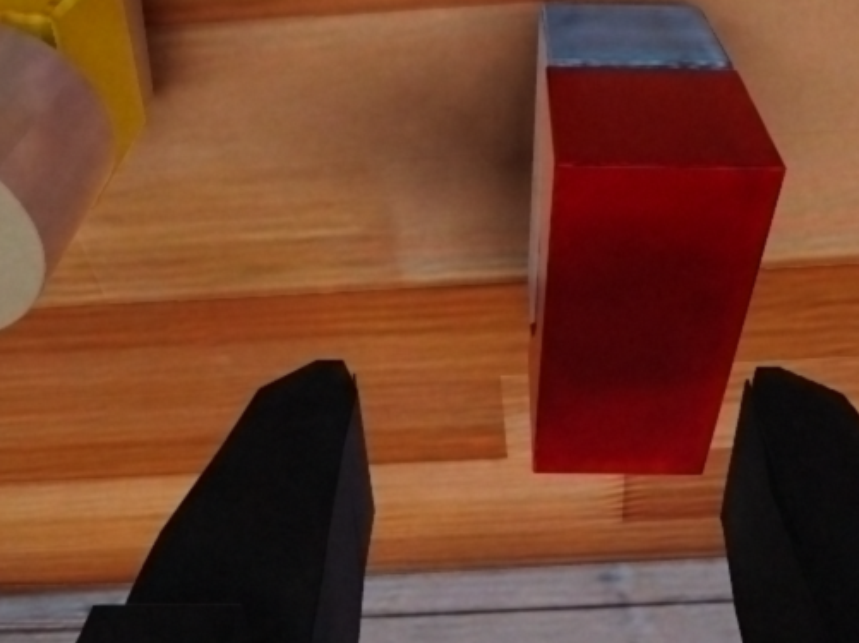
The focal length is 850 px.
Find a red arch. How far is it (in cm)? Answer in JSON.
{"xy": [662, 312], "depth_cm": 12.2}
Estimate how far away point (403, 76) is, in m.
0.16
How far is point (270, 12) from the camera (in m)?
0.15
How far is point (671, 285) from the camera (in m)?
0.12
